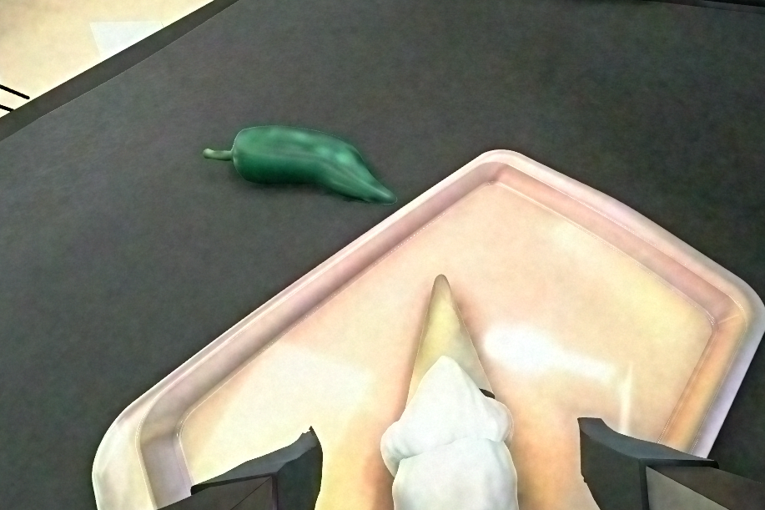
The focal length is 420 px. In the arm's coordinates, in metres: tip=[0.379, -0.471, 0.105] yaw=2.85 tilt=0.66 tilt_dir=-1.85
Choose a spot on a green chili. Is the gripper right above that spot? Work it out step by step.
Green chili: pixel (342, 161)
Spot straight below the gripper: (451, 487)
Gap right in the picture ≈ -0.056 m
Gap up in the picture ≈ 0.144 m
Picture right, in the arm's axes = (cos(yaw), sin(yaw)) = (cos(2.85), sin(2.85)) = (-0.958, 0.287)
Picture up, in the arm's axes = (-sin(yaw), cos(yaw)) = (-0.287, -0.958)
Move = gap right · picture right + gap up · picture up = -0.056 · (-0.958, 0.287) + 0.144 · (-0.287, -0.958) = (0.012, -0.154) m
Goal = tip + move = (0.379, -0.471) + (0.012, -0.154) = (0.391, -0.625) m
Distance to move = √(0.012² + (-0.154)²) = 0.154 m
Lined up (within 0.02 m)? 0.154 ≥ 0.02, so no
